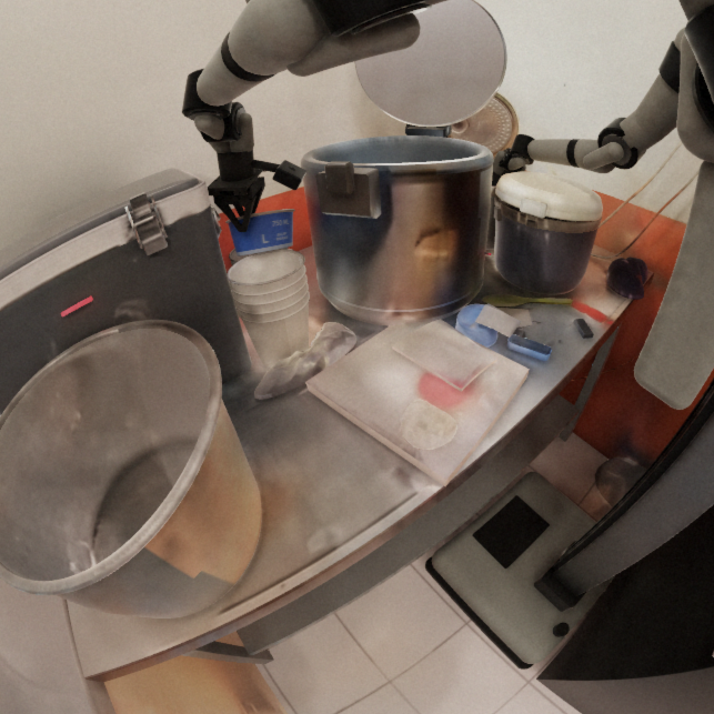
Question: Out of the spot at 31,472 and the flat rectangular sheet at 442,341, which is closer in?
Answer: It looks like the spot at 31,472 is nearer.

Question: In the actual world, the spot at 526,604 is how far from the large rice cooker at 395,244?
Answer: My estimate is 96.1 cm.

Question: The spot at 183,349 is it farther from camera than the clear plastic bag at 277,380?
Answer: No.

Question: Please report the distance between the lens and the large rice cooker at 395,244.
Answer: 56.9 cm, roughly.

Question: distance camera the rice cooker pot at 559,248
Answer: Roughly 63.0 cm from the viewpoint.

